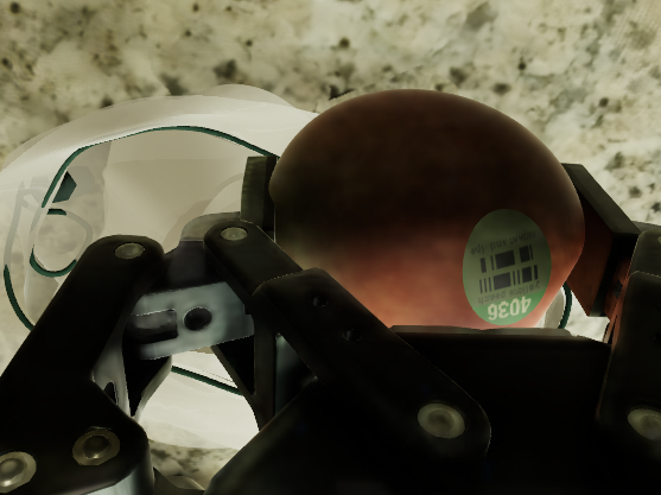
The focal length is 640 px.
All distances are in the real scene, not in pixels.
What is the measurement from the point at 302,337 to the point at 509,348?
0.108 feet

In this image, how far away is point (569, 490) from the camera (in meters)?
0.077

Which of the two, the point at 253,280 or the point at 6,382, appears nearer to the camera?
the point at 6,382

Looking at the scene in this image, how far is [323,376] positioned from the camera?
87 mm

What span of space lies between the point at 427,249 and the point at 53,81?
0.206 m

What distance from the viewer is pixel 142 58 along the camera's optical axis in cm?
25.8

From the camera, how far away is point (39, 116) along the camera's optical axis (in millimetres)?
268

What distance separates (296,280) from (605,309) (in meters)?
0.076

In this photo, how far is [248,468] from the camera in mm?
77

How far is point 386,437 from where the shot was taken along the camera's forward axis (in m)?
0.078

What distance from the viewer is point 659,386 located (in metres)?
0.084

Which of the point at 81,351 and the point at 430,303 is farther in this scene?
the point at 430,303

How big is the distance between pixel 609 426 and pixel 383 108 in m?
0.076

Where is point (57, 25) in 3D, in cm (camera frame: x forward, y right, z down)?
(24.9, -10.9, -8.8)

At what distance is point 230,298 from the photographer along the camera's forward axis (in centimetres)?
11.9

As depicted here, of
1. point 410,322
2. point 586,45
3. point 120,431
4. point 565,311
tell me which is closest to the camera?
point 120,431

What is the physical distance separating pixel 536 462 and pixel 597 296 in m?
0.068

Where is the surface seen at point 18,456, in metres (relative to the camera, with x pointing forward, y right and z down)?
(0.074, -0.036, 0.024)

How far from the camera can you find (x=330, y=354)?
0.282ft

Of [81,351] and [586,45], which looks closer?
[81,351]

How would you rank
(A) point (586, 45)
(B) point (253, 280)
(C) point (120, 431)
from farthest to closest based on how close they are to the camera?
(A) point (586, 45)
(B) point (253, 280)
(C) point (120, 431)

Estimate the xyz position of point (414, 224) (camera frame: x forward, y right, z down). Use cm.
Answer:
(12.0, 1.6, -0.4)
